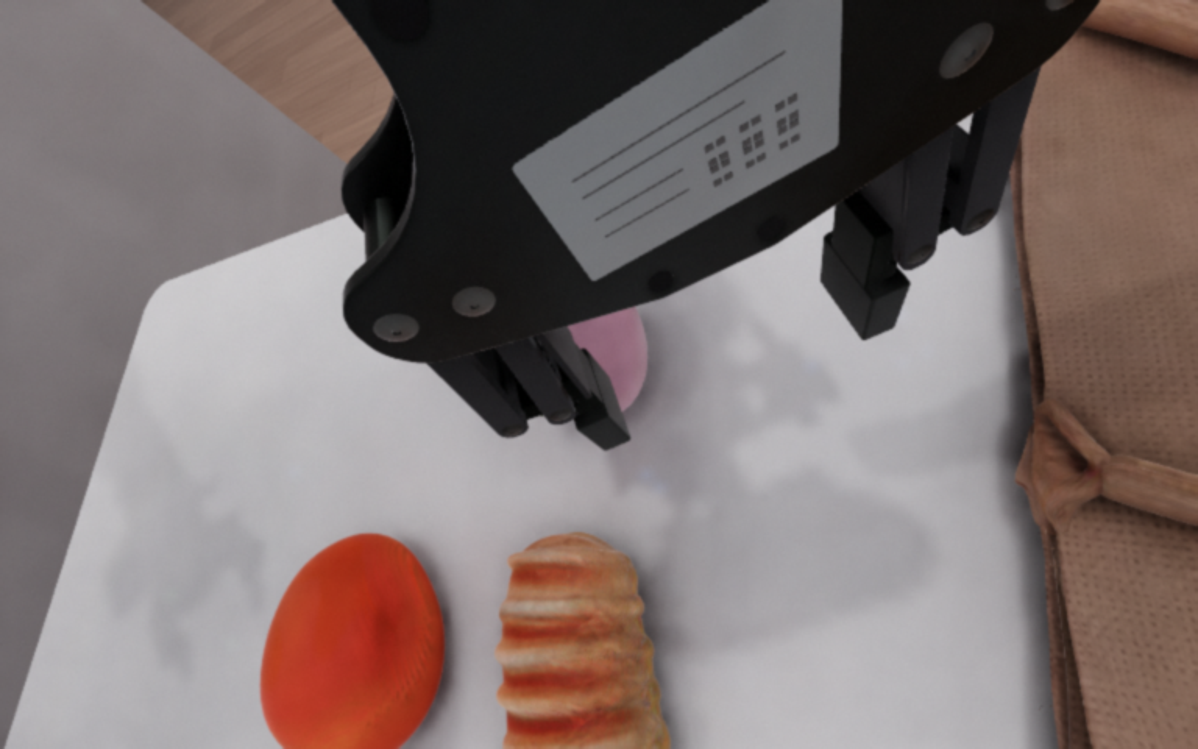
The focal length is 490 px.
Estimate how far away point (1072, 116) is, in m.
0.170
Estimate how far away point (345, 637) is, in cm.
20.3
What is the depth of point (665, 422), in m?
0.222
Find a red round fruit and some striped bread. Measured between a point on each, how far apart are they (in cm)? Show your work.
Red round fruit: at (382, 628), depth ≈ 21.4 cm
Striped bread: at (571, 670), depth ≈ 17.0 cm
Difference in the image plane ≈ 8.5 cm
Depth difference = 21.4 - 17.0 = 4.4 cm
Straight-line distance = √(difference in the image plane² + depth difference²) = √(8.5² + 4.4²) = 9.6 cm
